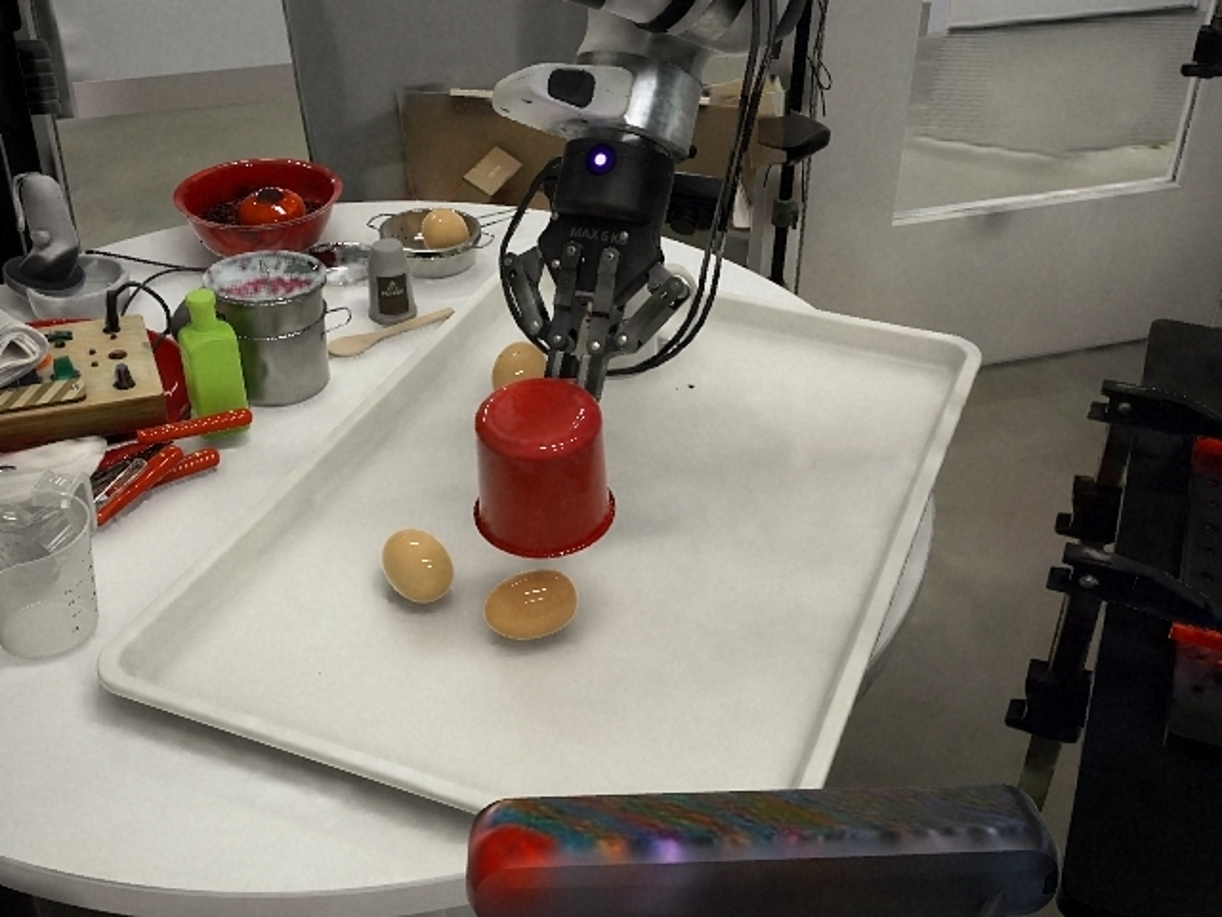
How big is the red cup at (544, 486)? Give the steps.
Real size ≈ 11.4 cm
Edges: (544, 378), (544, 559)
Apparent size = 559 - 378 = 181 px
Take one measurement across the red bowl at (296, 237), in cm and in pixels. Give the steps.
Real size ≈ 14.6 cm
Edges: (179, 211), (333, 203)
Apparent size = √((333 - 179)² + (211 - 203)²) = 154 px
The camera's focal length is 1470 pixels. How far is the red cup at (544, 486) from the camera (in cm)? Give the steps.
Depth = focal length × real size / apparent size = 1470 × 11.4 / 181 = 92.6 cm
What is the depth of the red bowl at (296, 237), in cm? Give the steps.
Depth = focal length × real size / apparent size = 1470 × 14.6 / 154 = 139.4 cm
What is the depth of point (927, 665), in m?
2.05
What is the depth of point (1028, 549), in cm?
227.7
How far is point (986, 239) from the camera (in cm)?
254.6
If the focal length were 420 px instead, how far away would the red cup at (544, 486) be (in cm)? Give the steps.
Depth = focal length × real size / apparent size = 420 × 11.4 / 181 = 26.5 cm
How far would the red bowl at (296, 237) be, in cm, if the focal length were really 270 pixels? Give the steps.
Depth = focal length × real size / apparent size = 270 × 14.6 / 154 = 25.6 cm
